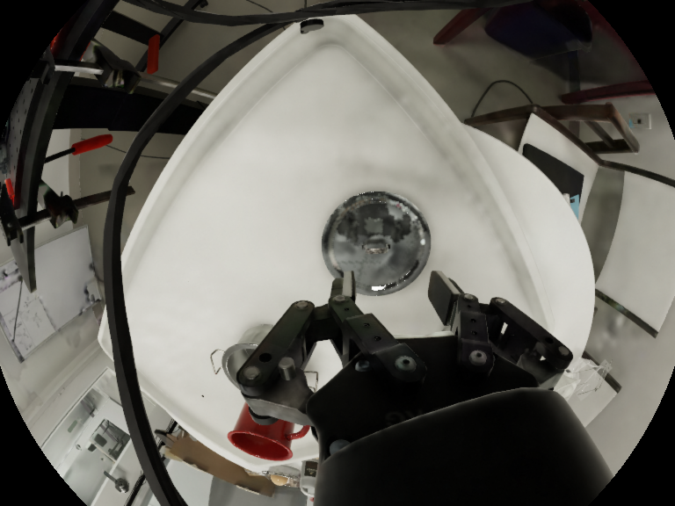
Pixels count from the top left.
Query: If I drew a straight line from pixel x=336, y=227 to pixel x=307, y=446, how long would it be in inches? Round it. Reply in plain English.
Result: That's roughly 16 inches.
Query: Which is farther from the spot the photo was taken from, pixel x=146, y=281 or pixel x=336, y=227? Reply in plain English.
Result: My answer is pixel x=146, y=281.
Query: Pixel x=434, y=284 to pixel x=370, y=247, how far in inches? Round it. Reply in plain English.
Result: Around 3 inches.
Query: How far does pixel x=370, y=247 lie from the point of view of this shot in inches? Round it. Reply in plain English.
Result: Its depth is about 9 inches.
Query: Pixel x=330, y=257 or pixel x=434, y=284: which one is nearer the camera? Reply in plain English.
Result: The closer one is pixel x=434, y=284.
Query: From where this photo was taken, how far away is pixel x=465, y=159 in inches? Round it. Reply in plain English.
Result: About 7 inches.
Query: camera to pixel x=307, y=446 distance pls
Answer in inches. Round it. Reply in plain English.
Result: About 14 inches from the camera.
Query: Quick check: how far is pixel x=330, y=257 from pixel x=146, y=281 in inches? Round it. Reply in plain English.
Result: Close to 10 inches.
